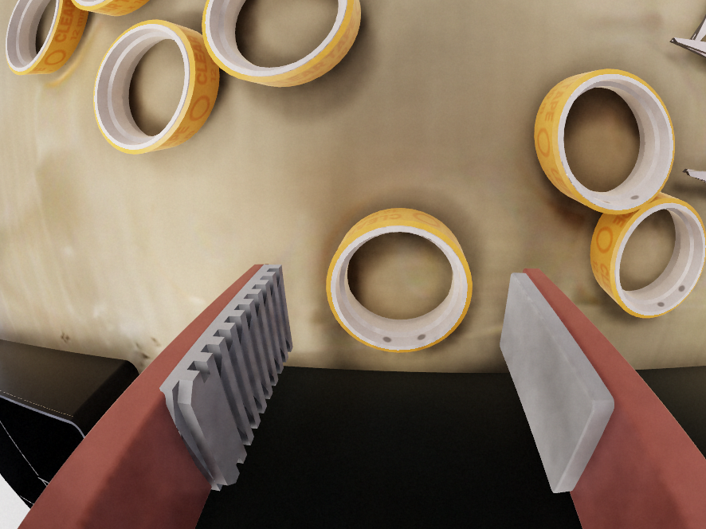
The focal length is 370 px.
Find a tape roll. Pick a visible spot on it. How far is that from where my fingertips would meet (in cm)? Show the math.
Where the fingertips would meet: at (395, 308), depth: about 7.7 cm
Tape roll: at (348, 311), depth: about 9.2 cm
Forward = object depth - fingertip depth = 9.2 - 7.7 = 1.5 cm
Right of the fingertips: about -1.2 cm
Down from the fingertips: about 0.1 cm
Straight-line distance = sqrt(forward^2 + right^2 + down^2) = sqrt(1.5^2 + (-1.2)^2 + 0.1^2) = 1.9 cm
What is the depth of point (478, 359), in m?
0.110
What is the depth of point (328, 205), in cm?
8.9
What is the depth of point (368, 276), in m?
0.098
